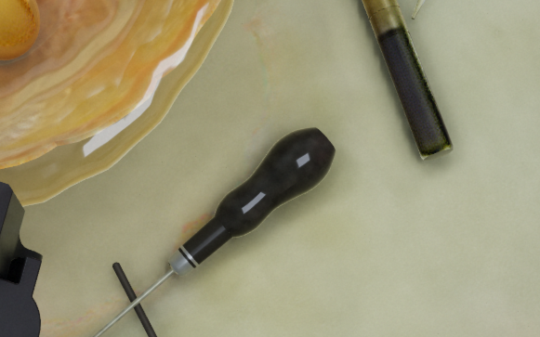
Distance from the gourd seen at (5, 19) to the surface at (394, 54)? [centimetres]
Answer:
14.5 centimetres
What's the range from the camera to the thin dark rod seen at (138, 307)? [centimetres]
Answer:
35.3 centimetres
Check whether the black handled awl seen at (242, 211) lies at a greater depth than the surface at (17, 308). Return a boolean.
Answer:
true
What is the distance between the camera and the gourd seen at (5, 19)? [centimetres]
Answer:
34.4 centimetres
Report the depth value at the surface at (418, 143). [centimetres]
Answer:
36.2 centimetres
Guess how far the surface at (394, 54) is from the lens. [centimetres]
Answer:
36.6 centimetres
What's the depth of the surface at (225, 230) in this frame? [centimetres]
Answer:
35.0 centimetres
